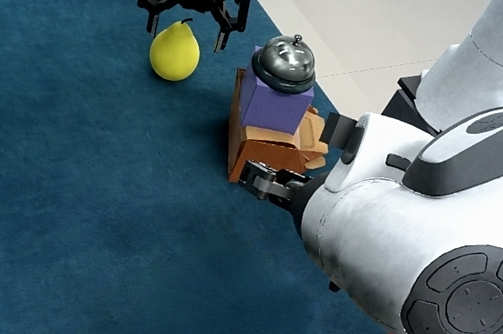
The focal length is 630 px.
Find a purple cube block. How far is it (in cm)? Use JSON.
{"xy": [285, 111], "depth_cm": 76.3}
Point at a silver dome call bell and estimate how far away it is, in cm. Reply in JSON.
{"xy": [279, 60], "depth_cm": 72.0}
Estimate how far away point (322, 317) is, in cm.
74.5
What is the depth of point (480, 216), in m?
0.344
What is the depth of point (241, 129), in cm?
78.2
